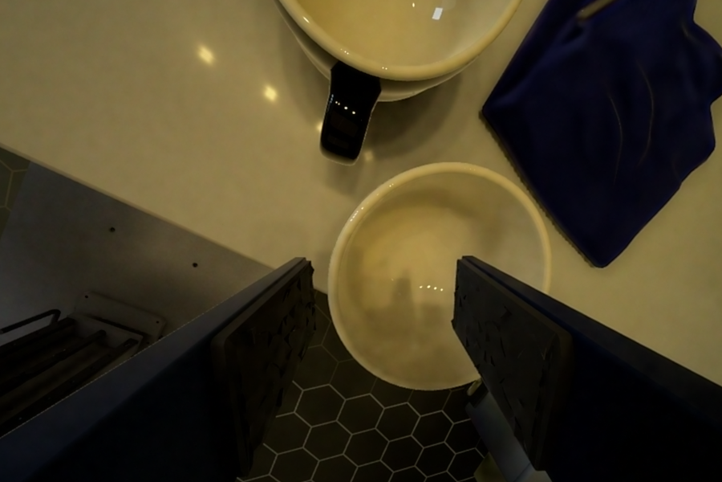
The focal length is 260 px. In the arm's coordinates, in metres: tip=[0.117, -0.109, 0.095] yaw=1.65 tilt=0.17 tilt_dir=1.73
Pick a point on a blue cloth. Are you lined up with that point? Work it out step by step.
Blue cloth: pixel (620, 30)
Where the gripper would land: (361, 255)
Error right in the picture ~ 0.162 m
Error up in the picture ~ 0.132 m
Picture right, in the arm's axes = (cos(yaw), sin(yaw)) = (cos(1.65), sin(1.65)) = (-0.079, 0.997)
Picture up, in the arm's axes = (-sin(yaw), cos(yaw)) = (-0.997, -0.079)
Move = error right * picture right + error up * picture up = 0.162 * (-0.079, 0.997) + 0.132 * (-0.997, -0.079) = (-0.144, 0.151) m
Goal = tip + move = (0.117, -0.109) + (-0.144, 0.151) = (-0.027, 0.042) m
Distance to move = sqrt((-0.144)**2 + 0.151**2) = 0.209 m
Lined up (within 0.02 m)? 0.209 >= 0.02, so no
